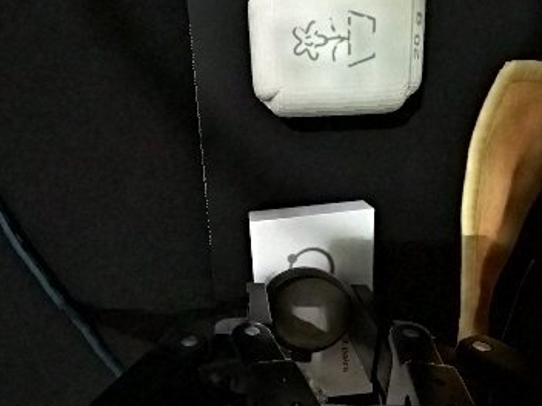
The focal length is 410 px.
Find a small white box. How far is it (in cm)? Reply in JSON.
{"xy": [325, 231], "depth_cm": 16.0}
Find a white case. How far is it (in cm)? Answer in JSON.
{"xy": [341, 36], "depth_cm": 13.3}
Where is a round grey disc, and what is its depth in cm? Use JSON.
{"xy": [310, 323], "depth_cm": 16.1}
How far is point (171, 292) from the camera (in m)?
0.207
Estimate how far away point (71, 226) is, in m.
0.197
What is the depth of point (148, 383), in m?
0.098
